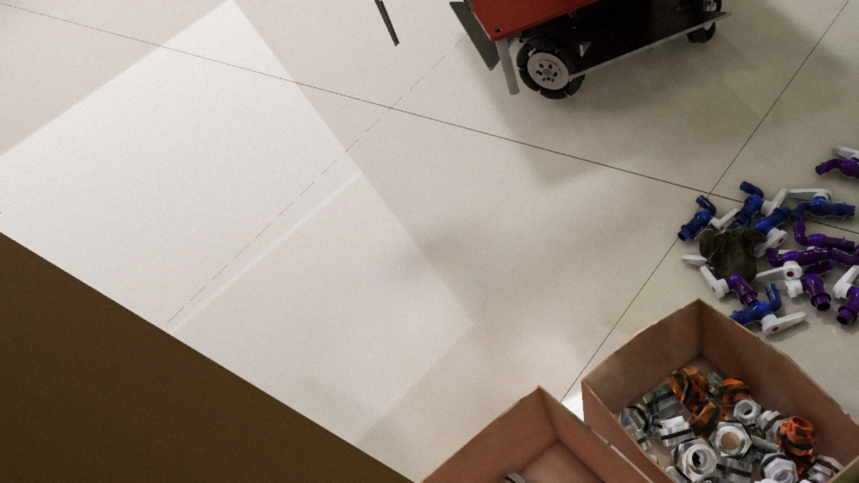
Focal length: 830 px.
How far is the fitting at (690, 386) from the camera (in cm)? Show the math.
Physical span ≈ 5.2 cm
Endpoints: (679, 371), (702, 402)
Span in pixels = √((702 - 679)² + (402 - 371)²) = 39 px
Depth = focal length × physical span / span in pixels = 830 × 5.2 / 39 = 110.7 cm
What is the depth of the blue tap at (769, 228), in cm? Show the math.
Physical span ≈ 5.1 cm
Endpoints: (762, 217), (780, 244)
Span in pixels = √((780 - 762)² + (244 - 217)²) = 32 px
Depth = focal length × physical span / span in pixels = 830 × 5.1 / 32 = 132.3 cm
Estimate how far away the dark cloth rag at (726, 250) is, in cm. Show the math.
Physical span ≈ 9.7 cm
Endpoints: (694, 240), (754, 259)
Span in pixels = √((754 - 694)² + (259 - 240)²) = 63 px
Depth = focal length × physical span / span in pixels = 830 × 9.7 / 63 = 127.8 cm
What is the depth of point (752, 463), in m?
1.04
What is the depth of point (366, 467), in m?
0.37
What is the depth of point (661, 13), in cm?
159.7
